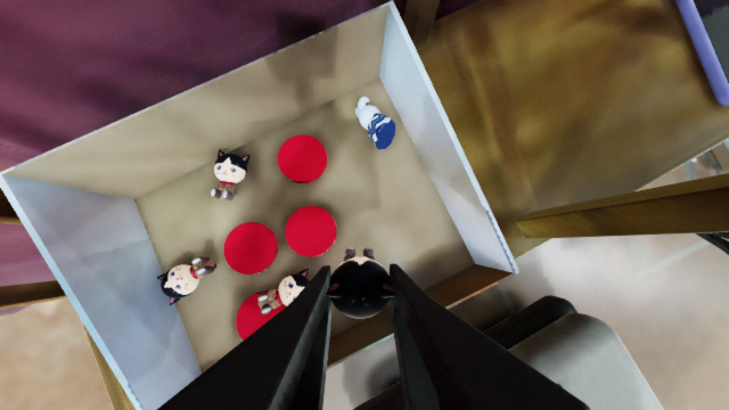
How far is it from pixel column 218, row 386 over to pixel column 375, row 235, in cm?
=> Approx. 19.4 cm.
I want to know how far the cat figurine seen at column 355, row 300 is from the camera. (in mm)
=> Approx. 95 mm.
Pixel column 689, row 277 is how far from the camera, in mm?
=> Approx. 607 mm.
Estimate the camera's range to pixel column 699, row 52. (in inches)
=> Approx. 10.5 in.
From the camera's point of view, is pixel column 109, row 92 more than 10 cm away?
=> Yes.
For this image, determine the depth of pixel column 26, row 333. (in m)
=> Approx. 0.559 m.
